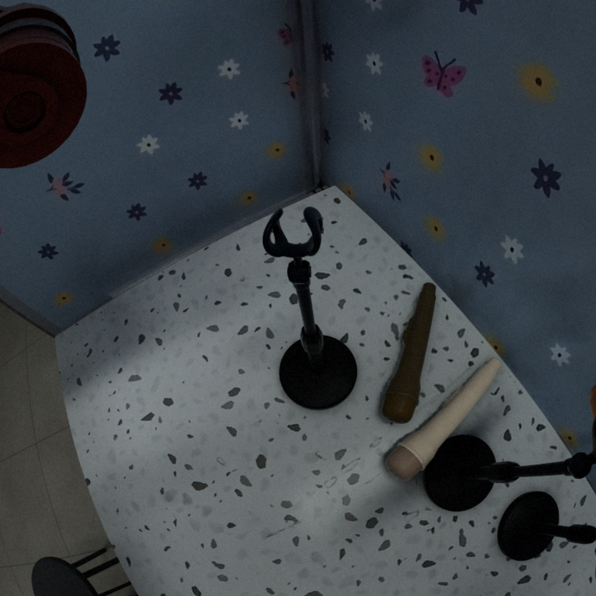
straight-line distance the brown microphone at pixel (402, 390) to the cream microphone at pixel (421, 452) - 0.086 m
camera depth of the brown microphone at pixel (402, 390) - 0.376 m
the cream microphone at pixel (421, 452) z-depth - 0.333 m
point (217, 186) depth - 0.582 m
sensor-to-black stand at pixel (538, 509) distance - 0.281 m
depth at point (547, 387) - 0.348 m
camera range to point (351, 386) - 0.420 m
distance from camera to point (462, 397) - 0.375 m
